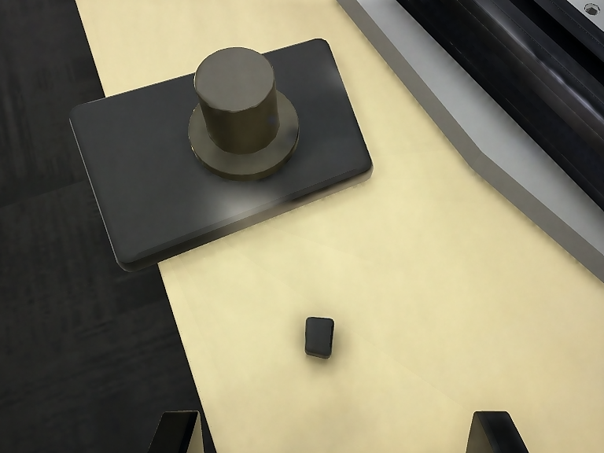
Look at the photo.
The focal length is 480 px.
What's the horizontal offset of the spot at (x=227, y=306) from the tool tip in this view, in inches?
1.2 inches to the left.

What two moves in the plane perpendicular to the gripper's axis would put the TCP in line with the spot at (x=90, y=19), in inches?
3.7 inches to the left and 3.4 inches up.

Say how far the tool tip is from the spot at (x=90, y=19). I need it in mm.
184 millimeters.

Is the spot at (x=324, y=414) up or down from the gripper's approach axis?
Down.

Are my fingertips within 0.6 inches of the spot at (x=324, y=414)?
No.

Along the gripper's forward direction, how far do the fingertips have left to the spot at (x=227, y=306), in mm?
46 millimeters.

